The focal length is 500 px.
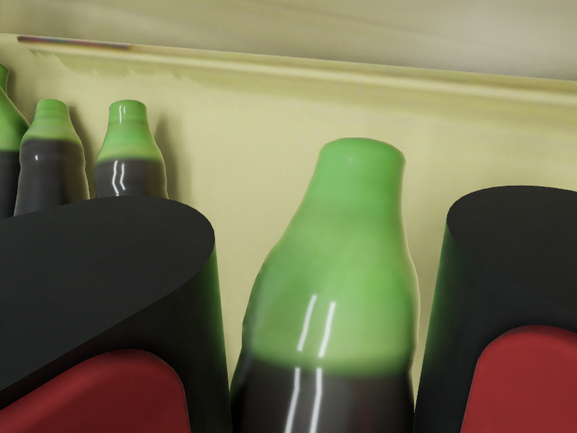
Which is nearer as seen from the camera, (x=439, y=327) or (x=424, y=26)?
(x=439, y=327)

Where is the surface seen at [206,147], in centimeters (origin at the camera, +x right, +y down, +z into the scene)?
(-3.4, -2.8, 20.4)

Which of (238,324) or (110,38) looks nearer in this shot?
(238,324)

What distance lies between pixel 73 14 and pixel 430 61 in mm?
182

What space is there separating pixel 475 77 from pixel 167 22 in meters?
0.140

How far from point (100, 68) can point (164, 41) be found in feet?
0.106

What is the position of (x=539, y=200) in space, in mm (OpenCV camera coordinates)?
(32, -2, 63)

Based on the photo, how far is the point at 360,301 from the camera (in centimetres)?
6.8

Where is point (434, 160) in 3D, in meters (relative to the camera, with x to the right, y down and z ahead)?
(0.047, -0.018, 0.161)

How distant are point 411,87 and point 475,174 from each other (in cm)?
3.4

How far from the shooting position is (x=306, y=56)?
187 millimetres

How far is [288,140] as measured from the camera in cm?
18.6

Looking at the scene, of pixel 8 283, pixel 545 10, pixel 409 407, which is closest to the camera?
pixel 8 283

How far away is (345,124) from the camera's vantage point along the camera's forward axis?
17.5 centimetres

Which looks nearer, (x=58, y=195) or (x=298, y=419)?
(x=298, y=419)

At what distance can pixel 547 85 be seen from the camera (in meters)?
0.134

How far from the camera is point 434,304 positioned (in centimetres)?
6.3

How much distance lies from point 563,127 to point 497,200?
0.095 meters

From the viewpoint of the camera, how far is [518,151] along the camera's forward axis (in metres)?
0.150

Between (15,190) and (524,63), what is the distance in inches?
8.38

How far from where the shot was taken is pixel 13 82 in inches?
10.37

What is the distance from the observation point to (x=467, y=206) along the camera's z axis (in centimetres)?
6.2

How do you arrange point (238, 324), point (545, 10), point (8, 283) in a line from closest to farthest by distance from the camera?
point (8, 283), point (545, 10), point (238, 324)
